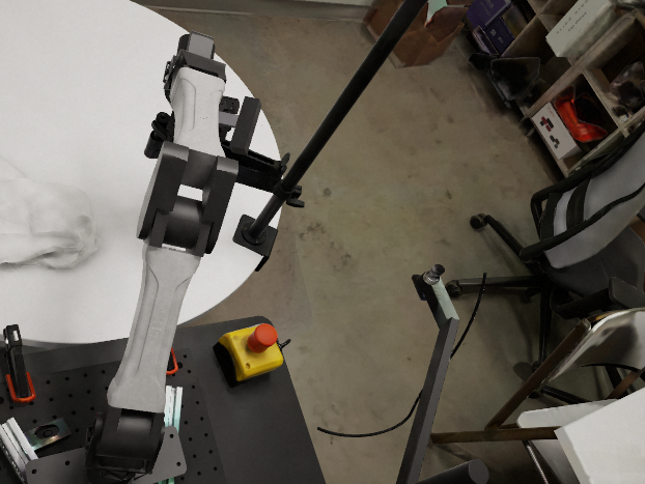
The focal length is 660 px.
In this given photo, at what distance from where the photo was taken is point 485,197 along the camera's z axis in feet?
9.622

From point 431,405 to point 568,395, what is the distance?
170.6 cm

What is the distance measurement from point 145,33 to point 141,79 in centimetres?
14.8

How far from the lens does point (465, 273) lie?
2634mm

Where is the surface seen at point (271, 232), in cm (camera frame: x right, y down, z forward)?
(-11.1, -2.0, 142.2)

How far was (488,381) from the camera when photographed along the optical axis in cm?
240.2

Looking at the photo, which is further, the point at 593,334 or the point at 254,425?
the point at 593,334

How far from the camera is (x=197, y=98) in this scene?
85.2 cm

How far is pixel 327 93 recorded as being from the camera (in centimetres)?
282.8

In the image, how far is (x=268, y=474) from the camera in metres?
1.012

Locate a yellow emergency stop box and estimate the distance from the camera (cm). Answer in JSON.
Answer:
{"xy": [232, 356], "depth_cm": 103.1}

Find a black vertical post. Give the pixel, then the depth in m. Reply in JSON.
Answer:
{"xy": [291, 178], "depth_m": 1.222}

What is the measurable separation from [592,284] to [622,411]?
73.0 cm

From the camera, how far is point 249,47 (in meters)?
2.766

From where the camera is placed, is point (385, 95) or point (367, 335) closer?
point (367, 335)

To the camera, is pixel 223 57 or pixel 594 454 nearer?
pixel 594 454

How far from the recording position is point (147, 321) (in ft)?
2.556

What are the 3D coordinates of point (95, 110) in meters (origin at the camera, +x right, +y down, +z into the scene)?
(-0.478, -0.278, 1.391)

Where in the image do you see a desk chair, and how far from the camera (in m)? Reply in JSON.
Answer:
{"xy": [612, 261], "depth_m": 2.416}

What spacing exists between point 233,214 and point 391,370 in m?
1.058
